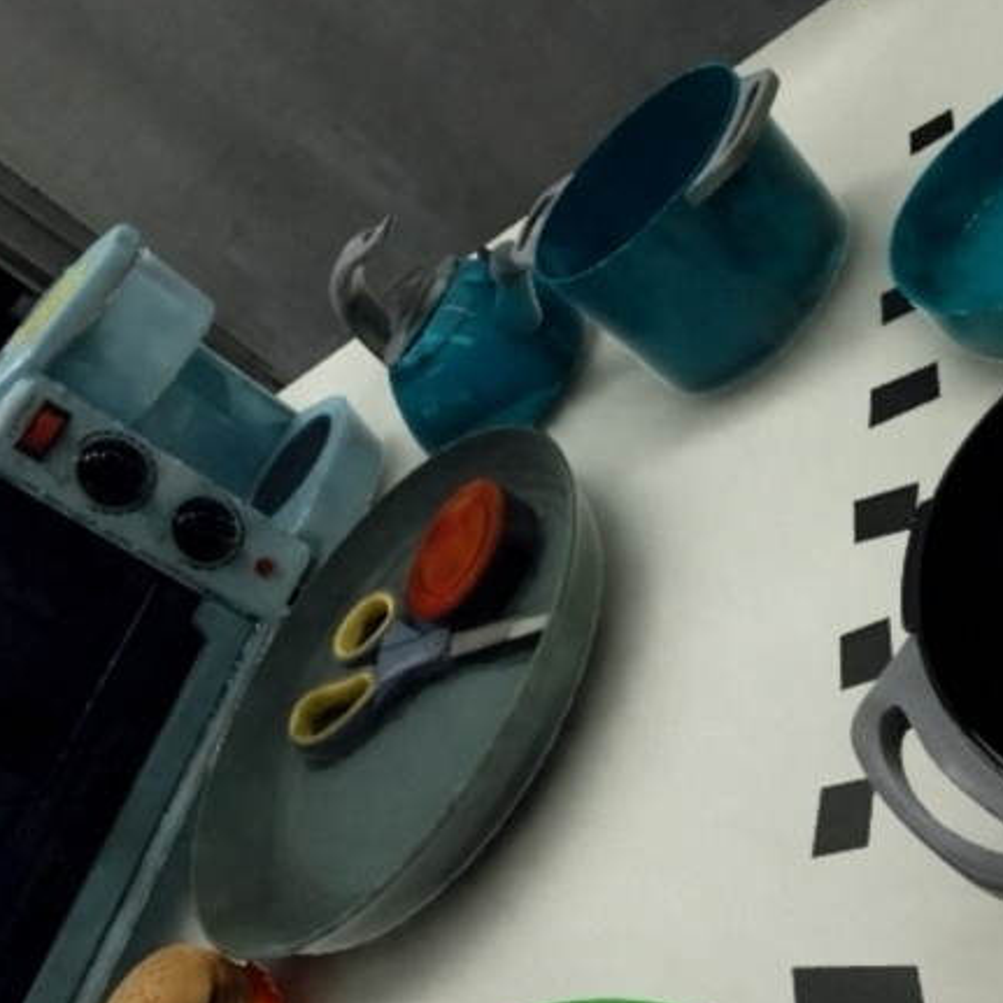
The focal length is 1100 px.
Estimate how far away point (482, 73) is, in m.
1.049
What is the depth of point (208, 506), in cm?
59.2
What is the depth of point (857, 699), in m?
0.316
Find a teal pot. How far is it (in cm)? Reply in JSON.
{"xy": [673, 287], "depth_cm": 42.1}
